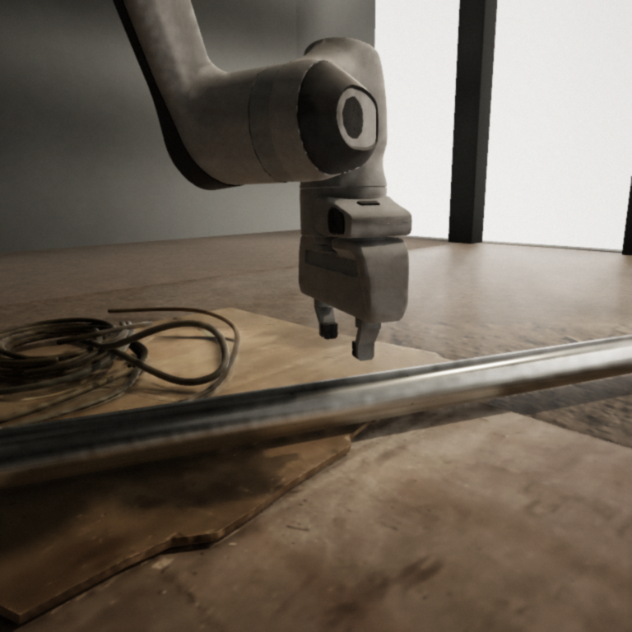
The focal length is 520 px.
For the coiled cable @ column 20, row 364 and the surface at column 457, row 490, whose distance to the camera is larger?
Answer: the coiled cable @ column 20, row 364
distance from camera to the surface at column 518, row 491 (cm)? A rough figure will do. Write numbers in words.
Answer: forty-seven centimetres
does the camera sit more than 80 centimetres from the dark grey metal pipe @ column 96, row 434
Answer: no
How far does the camera sit from the surface at column 318, row 223 (cm)? A rough figure will do. Write numbers in words.
Answer: fifty centimetres
Check whether the distance from the camera to the surface at column 357, row 114 is below 70 centimetres.
Answer: yes
what is distance of the surface at column 113, row 471 to the camera
In cm, please. A rough figure will do. Write numbers in words.
Answer: fifty centimetres
